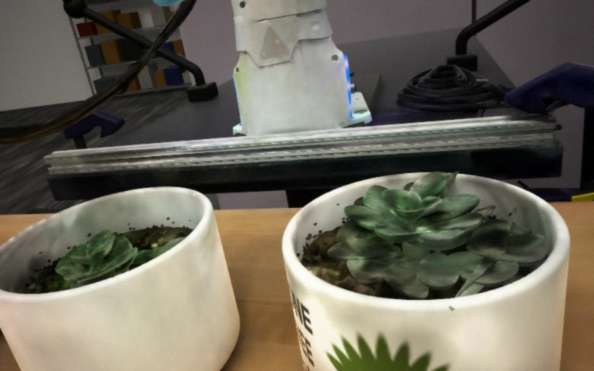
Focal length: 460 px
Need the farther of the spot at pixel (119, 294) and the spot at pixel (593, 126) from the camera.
I'd go with the spot at pixel (593, 126).

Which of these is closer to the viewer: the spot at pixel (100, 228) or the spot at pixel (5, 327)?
The spot at pixel (5, 327) is closer to the camera.

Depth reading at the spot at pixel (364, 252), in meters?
Somewhere near 0.138 m.

